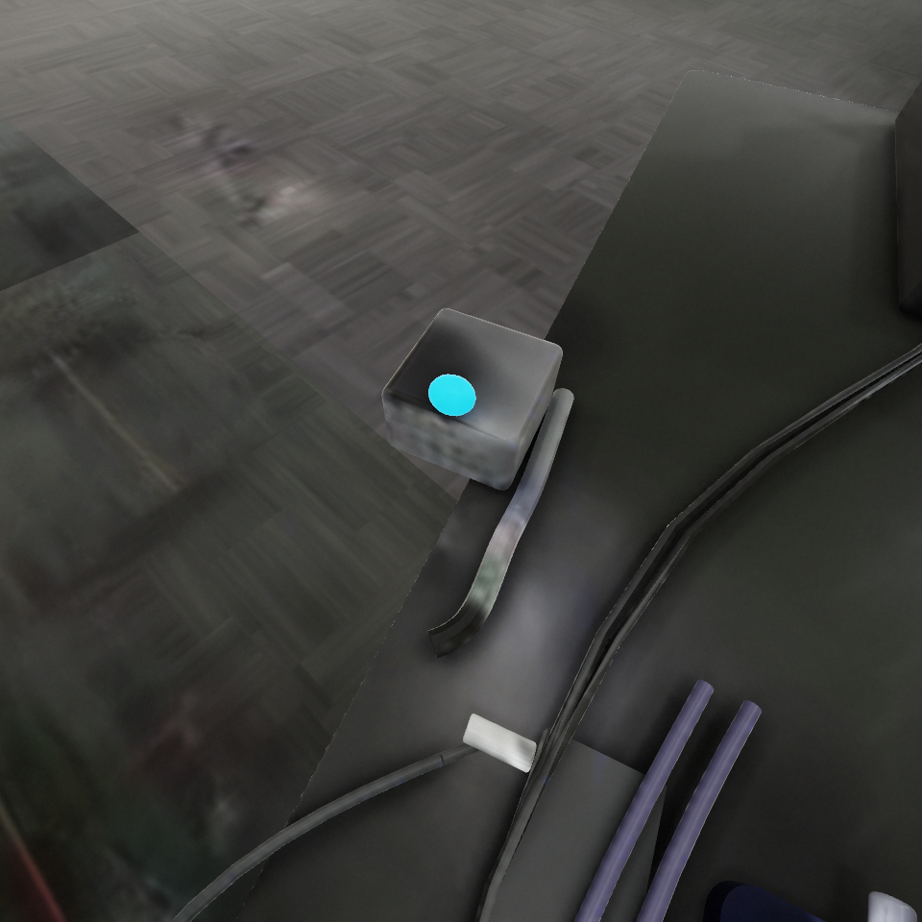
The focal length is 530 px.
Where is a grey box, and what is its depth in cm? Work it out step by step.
Location: (483, 386)
Edges: (438, 465), (495, 324)
Size in the image = √((495 - 438)² + (465 - 324)²) = 152 px
Actual size ≈ 7.8 cm
Depth = focal length · actual size / size in the image = 530 · 7.8 / 152 = 27.2 cm
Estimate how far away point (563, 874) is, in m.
0.17
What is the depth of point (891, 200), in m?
0.44
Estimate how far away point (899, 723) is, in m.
0.21
